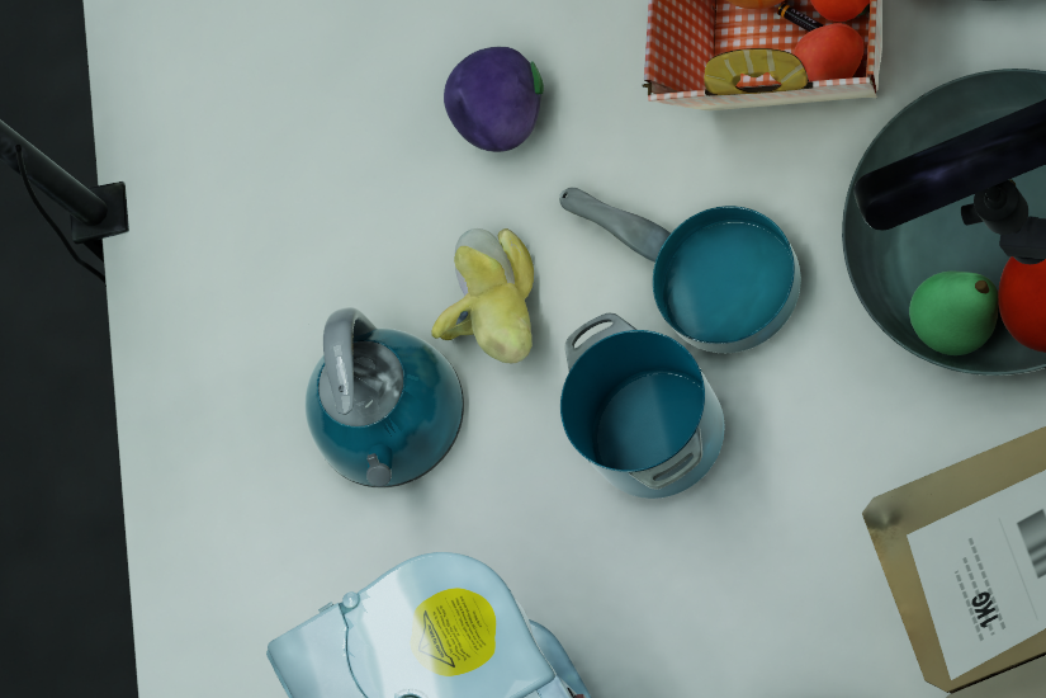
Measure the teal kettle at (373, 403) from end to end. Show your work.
True size ≈ 12.4 cm
Edges: (310, 374), (454, 442)
Size in the image = √((454 - 310)² + (442 - 374)²) = 159 px
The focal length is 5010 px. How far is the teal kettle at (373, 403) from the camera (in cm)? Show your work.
Depth = focal length · true size / size in the image = 5010 · 12.4 / 159 = 390.7 cm
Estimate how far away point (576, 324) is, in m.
3.901
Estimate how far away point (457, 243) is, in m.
3.907
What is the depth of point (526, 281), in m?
3.907
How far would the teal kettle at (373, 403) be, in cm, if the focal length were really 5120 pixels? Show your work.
Depth = focal length · true size / size in the image = 5120 · 12.4 / 159 = 399.3 cm
